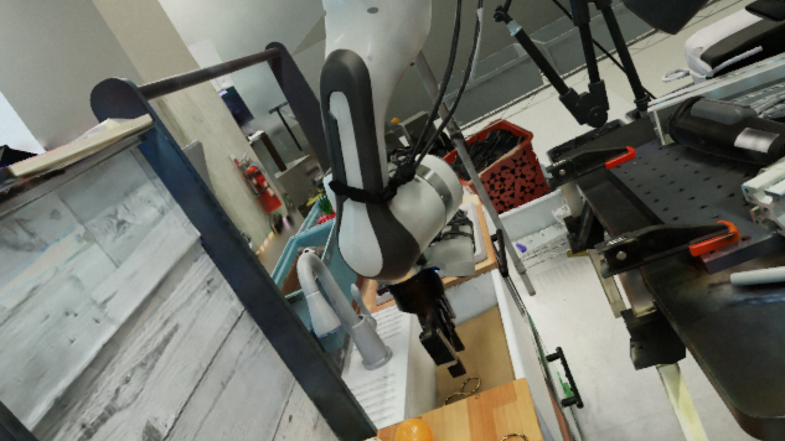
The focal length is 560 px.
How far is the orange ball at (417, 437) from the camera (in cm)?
61.9
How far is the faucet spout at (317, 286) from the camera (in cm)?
78.7
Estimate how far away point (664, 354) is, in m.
0.498
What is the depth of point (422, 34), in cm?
55.8
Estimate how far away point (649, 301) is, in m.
0.491
